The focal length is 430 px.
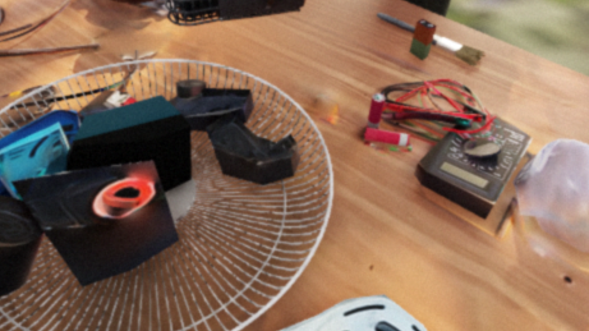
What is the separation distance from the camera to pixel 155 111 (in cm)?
41.4

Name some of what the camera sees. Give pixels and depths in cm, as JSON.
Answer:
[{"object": "white wire basket", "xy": [176, 194], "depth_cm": 42.9}, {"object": "black multimeter", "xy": [465, 183], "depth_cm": 42.3}]

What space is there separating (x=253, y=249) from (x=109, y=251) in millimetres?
117

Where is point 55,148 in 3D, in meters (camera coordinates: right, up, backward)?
(-0.201, 0.014, -0.369)

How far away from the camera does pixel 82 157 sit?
0.373m

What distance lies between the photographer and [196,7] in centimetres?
50.2

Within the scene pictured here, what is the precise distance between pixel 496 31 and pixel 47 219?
5.811 ft

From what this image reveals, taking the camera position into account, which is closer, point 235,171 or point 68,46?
point 235,171

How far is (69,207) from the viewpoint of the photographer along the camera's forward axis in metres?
0.324

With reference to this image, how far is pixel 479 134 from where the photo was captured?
475 millimetres

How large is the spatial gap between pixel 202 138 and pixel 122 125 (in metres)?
0.104

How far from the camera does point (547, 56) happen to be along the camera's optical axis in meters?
1.558

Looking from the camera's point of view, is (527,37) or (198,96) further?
(527,37)

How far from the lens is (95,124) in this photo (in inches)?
15.45

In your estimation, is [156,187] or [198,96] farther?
[198,96]

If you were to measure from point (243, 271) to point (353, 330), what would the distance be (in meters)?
0.105

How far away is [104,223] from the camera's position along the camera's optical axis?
0.323m

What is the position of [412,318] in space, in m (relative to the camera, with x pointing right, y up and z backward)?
(0.089, -0.116, -0.327)
